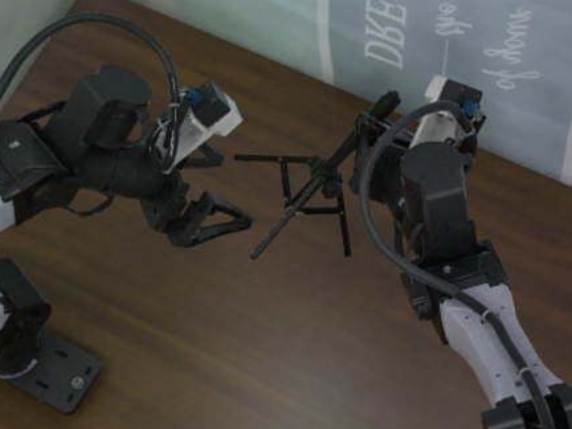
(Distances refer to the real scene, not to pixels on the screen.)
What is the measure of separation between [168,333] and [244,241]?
0.443 feet

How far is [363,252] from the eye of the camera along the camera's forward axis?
206.1cm

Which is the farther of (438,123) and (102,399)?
(102,399)

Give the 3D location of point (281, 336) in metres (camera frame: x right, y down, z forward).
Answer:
(-0.005, 0.133, 2.023)

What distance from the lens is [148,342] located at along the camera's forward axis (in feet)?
6.650

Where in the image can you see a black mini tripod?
[325,179]

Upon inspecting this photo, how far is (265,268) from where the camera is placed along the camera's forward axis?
2.058 metres

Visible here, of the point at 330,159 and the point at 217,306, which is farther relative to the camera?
the point at 217,306

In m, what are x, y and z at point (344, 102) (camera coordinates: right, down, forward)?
(0.068, -0.128, 2.141)

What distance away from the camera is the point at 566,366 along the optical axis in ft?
6.550

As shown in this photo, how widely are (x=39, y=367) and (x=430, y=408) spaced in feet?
1.384

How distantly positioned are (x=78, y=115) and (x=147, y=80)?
17.23 inches

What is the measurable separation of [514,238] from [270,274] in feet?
0.892

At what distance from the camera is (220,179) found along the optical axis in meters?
2.106

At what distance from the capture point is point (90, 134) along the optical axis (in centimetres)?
173.8

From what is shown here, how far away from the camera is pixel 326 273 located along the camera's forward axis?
2.053m

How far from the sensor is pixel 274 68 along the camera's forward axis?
216.3 cm

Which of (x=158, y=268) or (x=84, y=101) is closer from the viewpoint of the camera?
(x=84, y=101)
